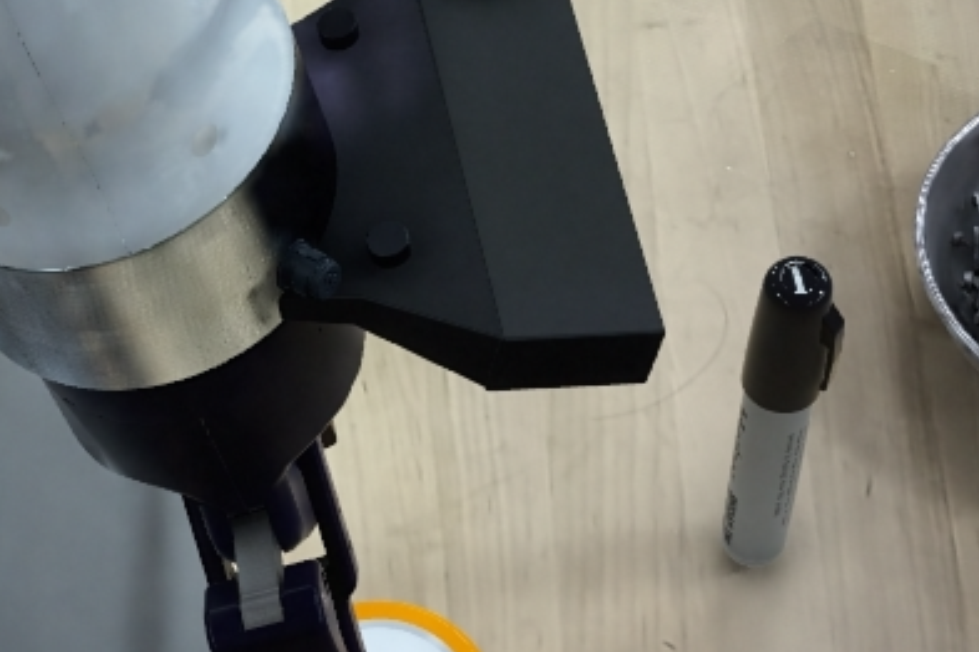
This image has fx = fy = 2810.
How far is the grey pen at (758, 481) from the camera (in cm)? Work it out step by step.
Actual size ≈ 2.0 cm
Opposite edges: (730, 476), (796, 488)
Apparent size = √((796 - 730)² + (488 - 476)²) = 67 px
Distance from the camera = focal length × actual size / apparent size = 2810 × 2.0 / 67 = 83.9 cm
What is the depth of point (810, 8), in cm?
104.1
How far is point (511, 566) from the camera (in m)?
0.897
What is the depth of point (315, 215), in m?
0.585
